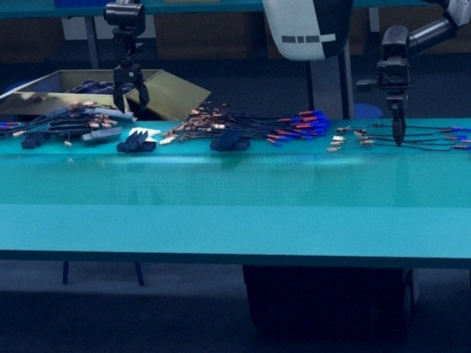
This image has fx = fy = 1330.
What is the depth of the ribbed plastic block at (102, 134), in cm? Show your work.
Physical size ≈ 14.6 cm
Edges: (80, 138), (121, 131)
Apparent size = √((121 − 80)² + (138 − 131)²) = 42 px
Depth = focal length × physical size / apparent size = 1330 × 14.6 / 42 = 462.3 cm
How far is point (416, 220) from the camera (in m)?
3.78
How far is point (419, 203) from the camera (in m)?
3.91
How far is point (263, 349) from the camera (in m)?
4.76
